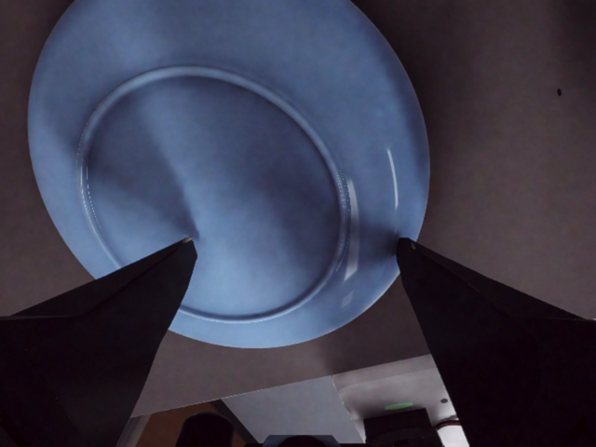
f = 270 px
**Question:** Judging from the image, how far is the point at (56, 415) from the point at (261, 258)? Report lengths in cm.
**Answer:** Approximately 8.1 centimetres.

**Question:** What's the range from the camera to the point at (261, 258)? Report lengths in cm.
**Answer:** It's 12.7 centimetres away.

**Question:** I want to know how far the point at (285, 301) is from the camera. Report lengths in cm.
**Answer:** Around 13.7 centimetres.

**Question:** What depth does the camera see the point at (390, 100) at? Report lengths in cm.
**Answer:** It's about 9.8 centimetres away.

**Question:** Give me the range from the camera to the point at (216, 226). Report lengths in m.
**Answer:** Somewhere near 0.122 metres.

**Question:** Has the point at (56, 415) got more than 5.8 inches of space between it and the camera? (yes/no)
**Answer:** no

